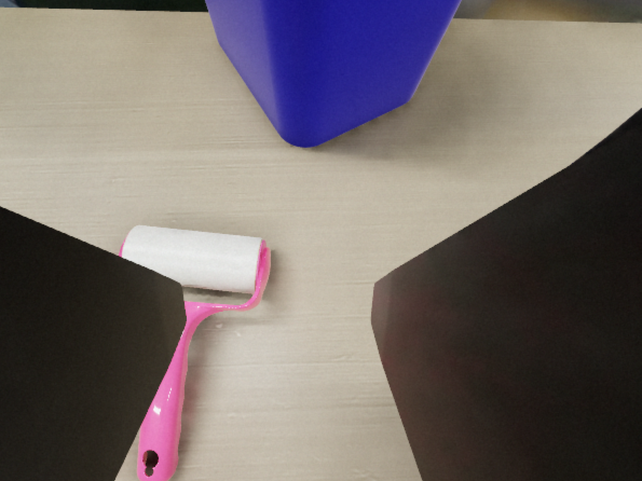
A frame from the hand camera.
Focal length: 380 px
**The pink lint roller handle at pixel (165, 415) sideways from the fingers: how far?
(A) left 0.078 meters (B) right 0.078 meters**
(A) left 0.078 meters

**The spot at pixel (304, 76) sideways from the fingers: how far?**
Right 0.010 meters.

**Do the fingers need to come up or go down in the wrist cam's view to aim at the pink lint roller handle at pixel (165, 415)?
(A) down (B) up**
(A) down

